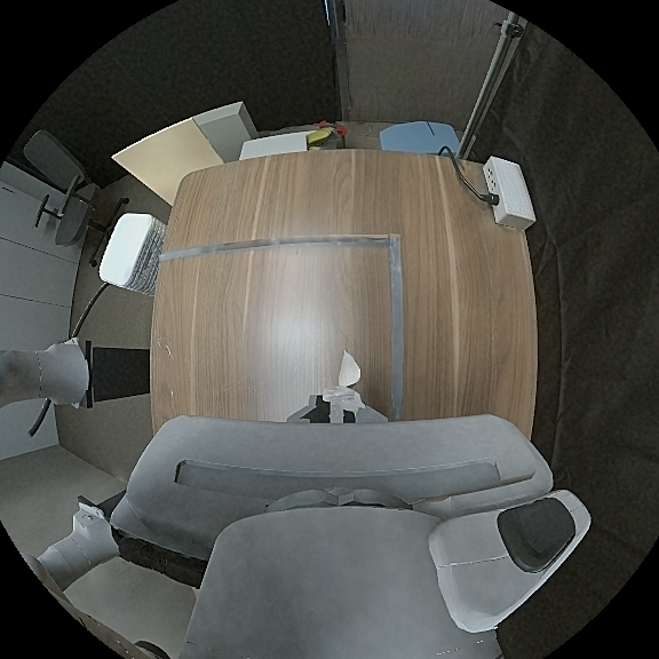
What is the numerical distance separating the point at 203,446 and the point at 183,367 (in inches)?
14.89

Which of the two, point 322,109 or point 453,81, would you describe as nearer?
point 453,81

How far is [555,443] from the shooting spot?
0.273 metres

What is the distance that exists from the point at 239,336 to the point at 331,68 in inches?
62.19

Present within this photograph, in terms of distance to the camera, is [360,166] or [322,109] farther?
[322,109]

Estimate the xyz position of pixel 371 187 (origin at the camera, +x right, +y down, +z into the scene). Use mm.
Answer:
(74, -259, 420)

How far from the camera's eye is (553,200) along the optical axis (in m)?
0.280

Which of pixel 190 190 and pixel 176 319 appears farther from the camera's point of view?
pixel 190 190

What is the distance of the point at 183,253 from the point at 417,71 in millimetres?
1639

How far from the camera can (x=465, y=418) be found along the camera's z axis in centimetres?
12.6

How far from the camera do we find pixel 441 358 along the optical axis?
37.9 cm

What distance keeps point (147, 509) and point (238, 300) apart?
386mm

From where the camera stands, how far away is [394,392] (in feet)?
1.251

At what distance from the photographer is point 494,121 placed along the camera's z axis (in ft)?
1.165

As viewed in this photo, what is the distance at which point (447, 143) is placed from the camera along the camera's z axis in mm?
993

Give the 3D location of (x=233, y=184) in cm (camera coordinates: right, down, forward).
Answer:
(-19.4, -29.7, 45.1)

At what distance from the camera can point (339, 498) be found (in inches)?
2.73
